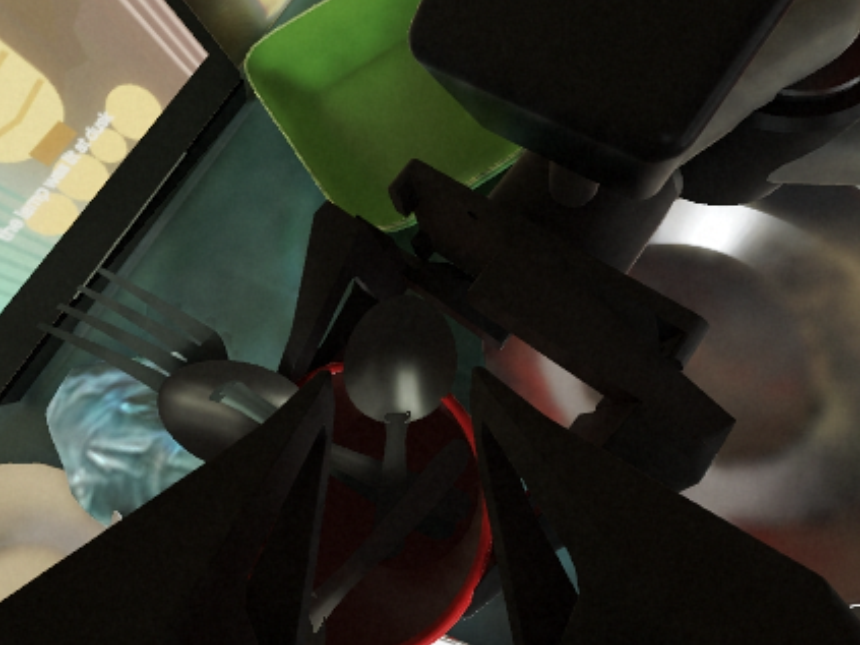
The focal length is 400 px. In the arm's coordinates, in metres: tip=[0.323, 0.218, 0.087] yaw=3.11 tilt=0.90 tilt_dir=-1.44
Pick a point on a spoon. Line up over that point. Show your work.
Spoon: at (421, 365)
Where the gripper would land: (414, 395)
Offset right in the image ≈ 0.004 m
Offset up in the image ≈ 0.009 m
Image right, in the arm's axes = (cos(yaw), sin(yaw)) = (cos(3.11), sin(3.11)) = (-1.000, 0.032)
Image up, in the arm's axes = (-sin(yaw), cos(yaw)) = (-0.032, -1.000)
Move = offset right · image right + offset up · image up = 0.004 · (-1.000, 0.032) + 0.009 · (-0.032, -1.000) = (-0.004, -0.009) m
New position = tip + move = (0.323, 0.218) + (-0.004, -0.009) = (0.319, 0.209) m
Distance to move = √((-0.004)² + (-0.009)²) = 0.010 m
Lined up to begin with (within 0.02 m)? 0.010 < 0.02, so yes
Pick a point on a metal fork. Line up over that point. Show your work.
Metal fork: at (155, 355)
Where the gripper would land: (414, 395)
Offset right in the image ≈ -0.072 m
Offset up in the image ≈ 0.011 m
Image right, in the arm's axes = (cos(yaw), sin(yaw)) = (cos(3.11), sin(3.11)) = (-1.000, 0.032)
Image up, in the arm's axes = (-sin(yaw), cos(yaw)) = (-0.032, -1.000)
Move = offset right · image right + offset up · image up = -0.072 · (-1.000, 0.032) + 0.011 · (-0.032, -1.000) = (0.072, -0.013) m
New position = tip + move = (0.323, 0.218) + (0.072, -0.013) = (0.395, 0.205) m
Distance to move = √(0.072² + (-0.013)²) = 0.073 m
Lined up to begin with (within 0.02 m)? 0.073 ≥ 0.02, so no
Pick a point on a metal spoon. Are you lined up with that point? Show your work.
Metal spoon: at (417, 499)
Where the gripper would land: (414, 395)
Offset right in the image ≈ -0.007 m
Offset up in the image ≈ -0.035 m
Image right, in the arm's axes = (cos(yaw), sin(yaw)) = (cos(3.11), sin(3.11)) = (-1.000, 0.032)
Image up, in the arm's axes = (-sin(yaw), cos(yaw)) = (-0.032, -1.000)
Move = offset right · image right + offset up · image up = -0.007 · (-1.000, 0.032) + (-0.035) · (-0.032, -1.000) = (0.008, 0.035) m
New position = tip + move = (0.323, 0.218) + (0.008, 0.035) = (0.331, 0.253) m
Distance to move = √(0.008² + 0.035²) = 0.036 m
Lined up (within 0.02 m)? 0.036 ≥ 0.02, so no
